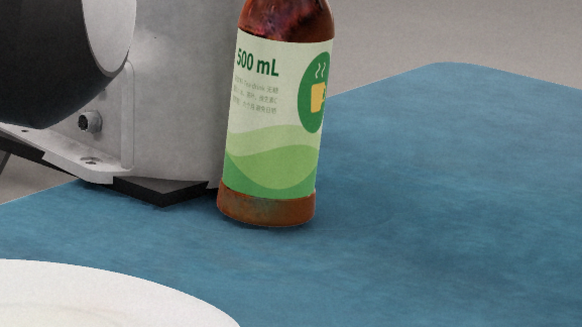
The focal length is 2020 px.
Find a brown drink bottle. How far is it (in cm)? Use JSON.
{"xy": [295, 46], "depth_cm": 133.3}
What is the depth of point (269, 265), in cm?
131.0
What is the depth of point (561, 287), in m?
1.326
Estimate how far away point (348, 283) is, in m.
1.294
